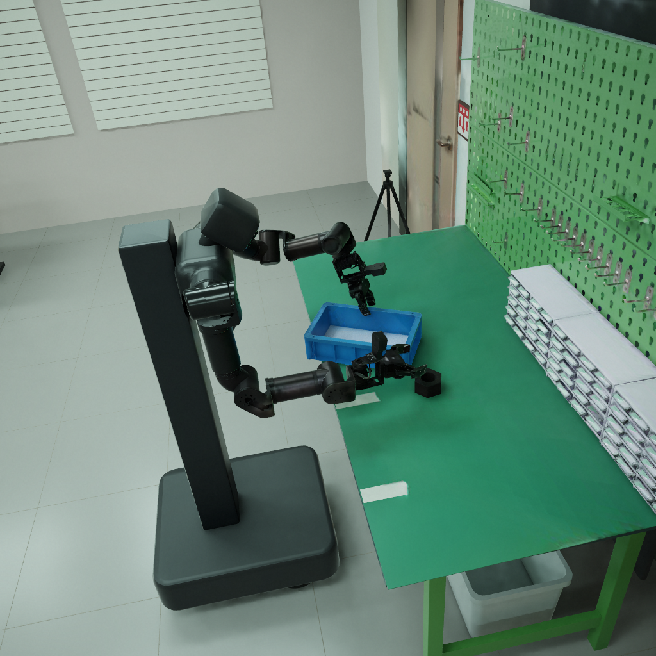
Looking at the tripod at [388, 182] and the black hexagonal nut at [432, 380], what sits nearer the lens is the black hexagonal nut.
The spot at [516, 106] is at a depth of 2.28 metres.
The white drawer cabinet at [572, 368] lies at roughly 1.88 metres from the camera.
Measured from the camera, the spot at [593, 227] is 1.91 metres away.
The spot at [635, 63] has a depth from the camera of 1.59 metres.
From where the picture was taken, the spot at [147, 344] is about 1.86 metres away.
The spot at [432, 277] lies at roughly 2.65 metres from the camera.
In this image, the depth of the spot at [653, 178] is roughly 1.60 metres.
